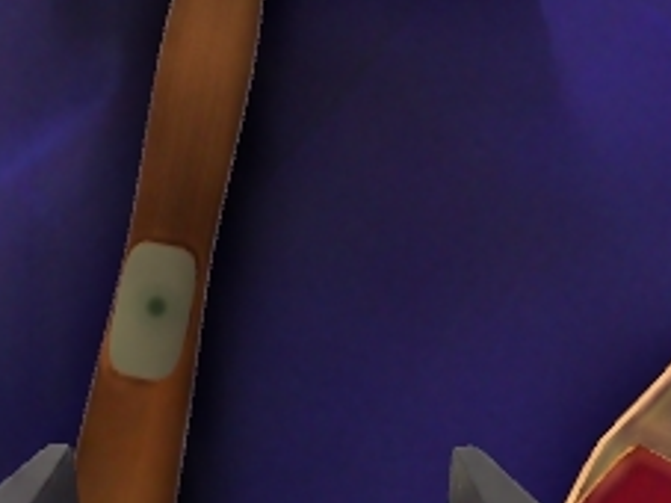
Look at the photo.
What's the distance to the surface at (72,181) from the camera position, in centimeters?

21.3

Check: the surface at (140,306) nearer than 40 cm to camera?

yes

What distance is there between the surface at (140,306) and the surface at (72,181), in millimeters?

36

